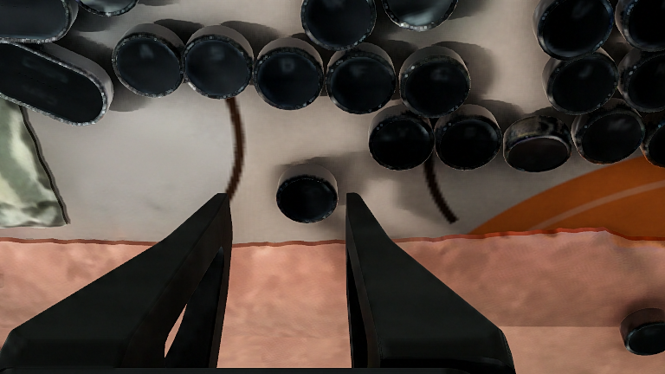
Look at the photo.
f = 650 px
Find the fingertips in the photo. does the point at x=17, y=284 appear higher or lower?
Lower

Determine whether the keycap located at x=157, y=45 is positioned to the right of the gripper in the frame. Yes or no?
No

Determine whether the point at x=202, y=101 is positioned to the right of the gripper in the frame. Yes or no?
No

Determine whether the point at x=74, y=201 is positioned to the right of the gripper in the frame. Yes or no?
No

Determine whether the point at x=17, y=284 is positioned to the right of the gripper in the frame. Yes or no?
No

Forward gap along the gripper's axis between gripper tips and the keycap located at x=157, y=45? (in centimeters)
0.5 cm

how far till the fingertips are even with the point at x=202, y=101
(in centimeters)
1.5 cm

